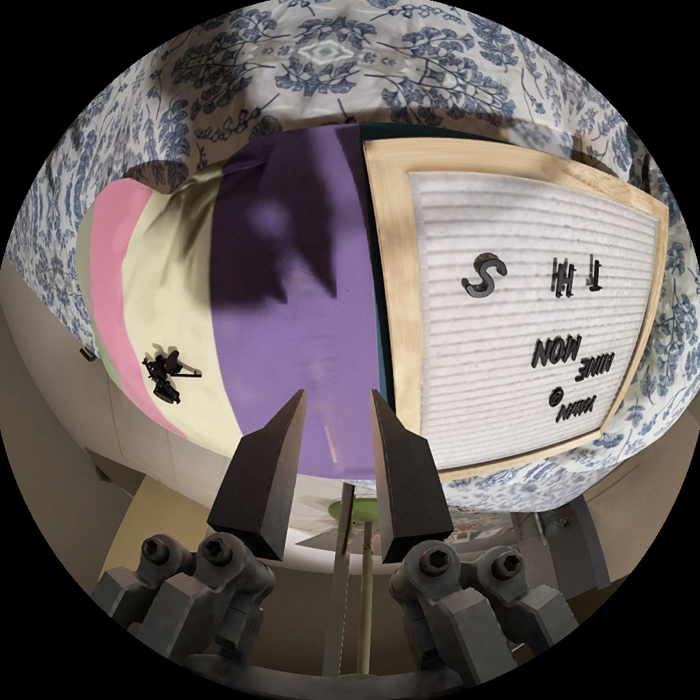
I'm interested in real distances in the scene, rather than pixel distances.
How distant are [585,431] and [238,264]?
0.314 meters

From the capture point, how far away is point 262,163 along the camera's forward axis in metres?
0.105

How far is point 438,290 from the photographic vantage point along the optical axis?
0.105 metres

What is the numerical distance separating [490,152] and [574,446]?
255 mm

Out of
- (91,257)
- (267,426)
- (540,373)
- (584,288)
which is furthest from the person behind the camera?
(91,257)

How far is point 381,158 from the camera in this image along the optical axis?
0.075m

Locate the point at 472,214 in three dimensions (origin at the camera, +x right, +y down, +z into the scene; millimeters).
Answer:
(53, -58, 86)

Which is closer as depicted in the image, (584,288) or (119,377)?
(584,288)

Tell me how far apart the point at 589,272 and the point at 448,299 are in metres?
0.094

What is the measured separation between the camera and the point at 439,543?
32 millimetres

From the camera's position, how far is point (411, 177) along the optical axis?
0.081 meters

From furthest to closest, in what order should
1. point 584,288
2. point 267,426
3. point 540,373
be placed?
point 540,373 > point 584,288 > point 267,426

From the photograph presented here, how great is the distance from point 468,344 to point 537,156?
0.102m

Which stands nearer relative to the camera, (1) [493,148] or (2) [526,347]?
(1) [493,148]

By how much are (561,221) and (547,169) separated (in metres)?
0.027

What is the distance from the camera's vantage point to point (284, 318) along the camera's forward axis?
12.6 centimetres

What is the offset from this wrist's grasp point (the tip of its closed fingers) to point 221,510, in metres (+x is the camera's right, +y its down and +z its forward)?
(-0.022, 0.016, -0.055)

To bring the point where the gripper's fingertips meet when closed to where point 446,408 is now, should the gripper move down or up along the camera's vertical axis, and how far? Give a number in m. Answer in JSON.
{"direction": "down", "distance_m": 0.019}

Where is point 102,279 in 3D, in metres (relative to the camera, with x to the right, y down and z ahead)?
(-0.234, -0.066, 0.143)

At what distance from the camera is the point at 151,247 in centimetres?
11.4

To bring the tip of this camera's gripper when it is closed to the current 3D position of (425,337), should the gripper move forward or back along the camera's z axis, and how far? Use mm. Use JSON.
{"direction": "forward", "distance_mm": 25}

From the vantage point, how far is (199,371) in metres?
0.141

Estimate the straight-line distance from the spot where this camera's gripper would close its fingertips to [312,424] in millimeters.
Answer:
82

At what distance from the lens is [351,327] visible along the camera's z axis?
0.436ft

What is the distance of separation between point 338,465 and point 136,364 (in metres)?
0.196

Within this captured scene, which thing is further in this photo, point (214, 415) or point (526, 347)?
point (214, 415)

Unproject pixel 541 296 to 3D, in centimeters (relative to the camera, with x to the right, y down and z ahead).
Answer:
(10.0, -2.8, 10.0)
